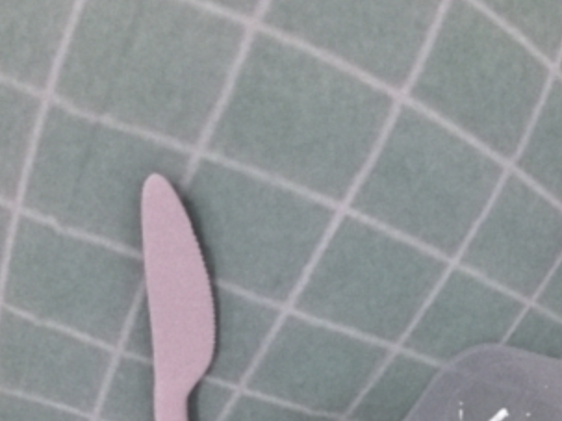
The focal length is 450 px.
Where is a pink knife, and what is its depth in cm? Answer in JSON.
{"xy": [182, 306], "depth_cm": 14.4}
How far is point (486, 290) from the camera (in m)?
0.15
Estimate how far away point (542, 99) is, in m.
0.12
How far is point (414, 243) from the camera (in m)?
0.14
